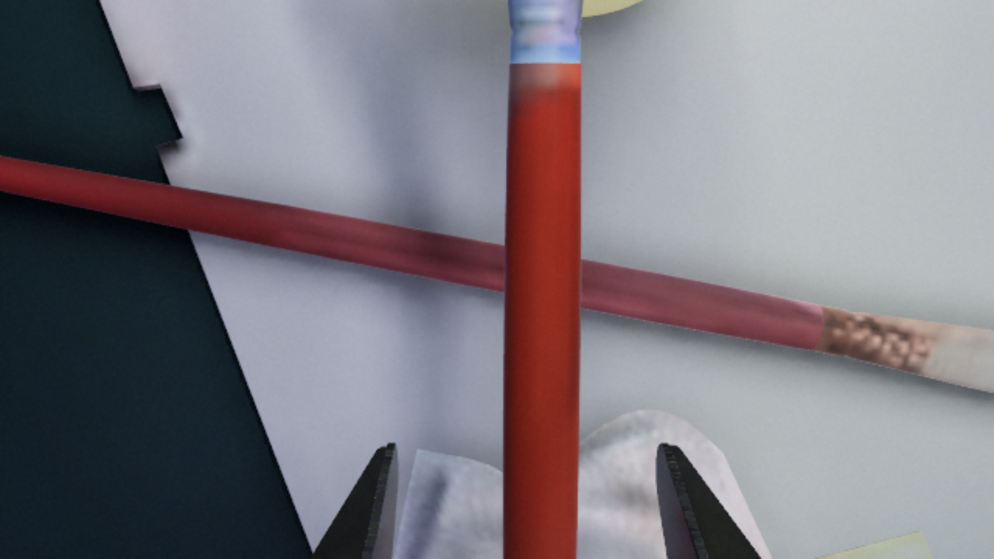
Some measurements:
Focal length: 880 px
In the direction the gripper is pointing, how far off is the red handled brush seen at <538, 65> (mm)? The axial distance from the jaws to the red handled brush seen at <538, 65> is 12 mm.
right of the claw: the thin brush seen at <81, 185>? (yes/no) no
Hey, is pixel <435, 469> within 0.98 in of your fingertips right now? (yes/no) no
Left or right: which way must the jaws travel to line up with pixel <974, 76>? The lateral correction needed for pixel <974, 76> is to the right.
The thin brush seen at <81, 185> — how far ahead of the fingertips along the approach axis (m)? The thin brush seen at <81, 185> lies ahead of the gripper tips, along the gripper axis, by 0.048 m.
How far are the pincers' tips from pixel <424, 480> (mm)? Straight-line range from the fingertips to pixel <424, 480>: 44 mm.
